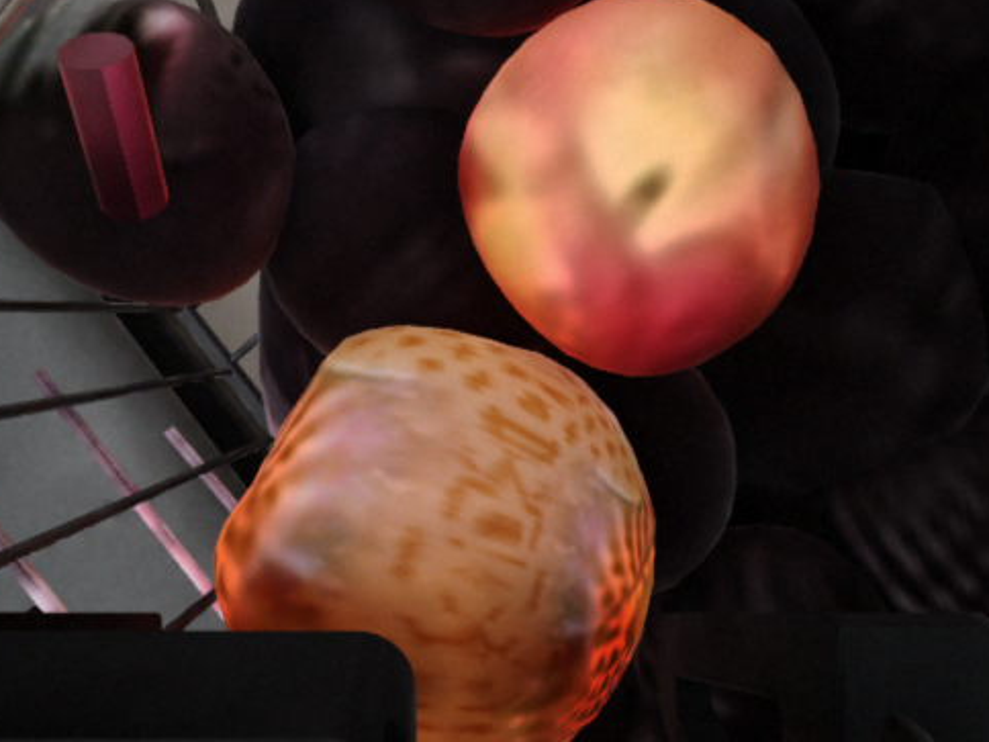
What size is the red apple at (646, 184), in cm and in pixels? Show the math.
Actual size: about 7.2 cm
Edge pixels: (542, 28), (746, 334)
Size in pixels = sqrt((746 - 542)^2 + (334 - 28)^2) = 368 px
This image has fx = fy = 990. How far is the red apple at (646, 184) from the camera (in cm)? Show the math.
Distance from the camera = focal length * actual size / size in pixels = 990 * 7.2 / 368 = 19.4 cm
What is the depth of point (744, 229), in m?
0.18
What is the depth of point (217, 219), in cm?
20.9
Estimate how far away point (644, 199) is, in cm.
18.2
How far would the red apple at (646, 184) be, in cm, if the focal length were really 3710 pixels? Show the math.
Distance from the camera = focal length * actual size / size in pixels = 3710 * 7.2 / 368 = 72.6 cm
